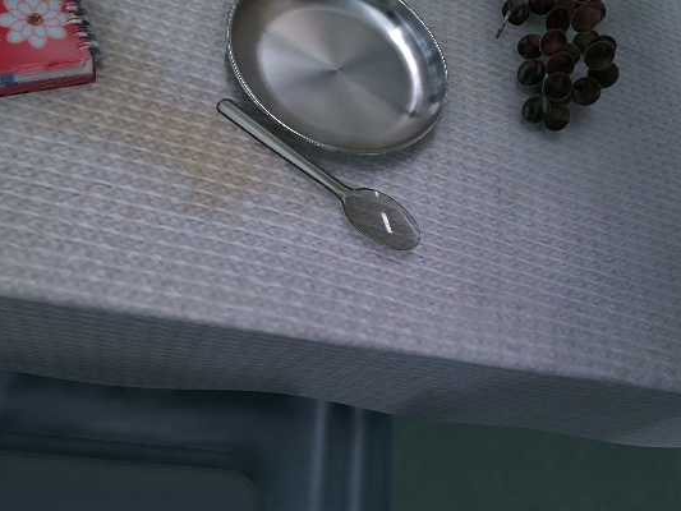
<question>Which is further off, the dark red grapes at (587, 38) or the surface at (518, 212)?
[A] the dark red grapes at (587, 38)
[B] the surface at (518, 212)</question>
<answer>[A] the dark red grapes at (587, 38)</answer>
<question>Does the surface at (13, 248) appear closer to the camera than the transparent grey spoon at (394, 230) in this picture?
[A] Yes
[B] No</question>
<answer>[A] Yes</answer>
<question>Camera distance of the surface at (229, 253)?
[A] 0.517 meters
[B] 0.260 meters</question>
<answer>[B] 0.260 meters</answer>
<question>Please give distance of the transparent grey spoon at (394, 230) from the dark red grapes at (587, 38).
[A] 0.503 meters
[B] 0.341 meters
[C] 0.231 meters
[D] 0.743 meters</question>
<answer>[C] 0.231 meters</answer>
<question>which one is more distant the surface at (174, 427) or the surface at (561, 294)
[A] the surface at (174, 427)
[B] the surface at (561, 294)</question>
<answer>[A] the surface at (174, 427)</answer>
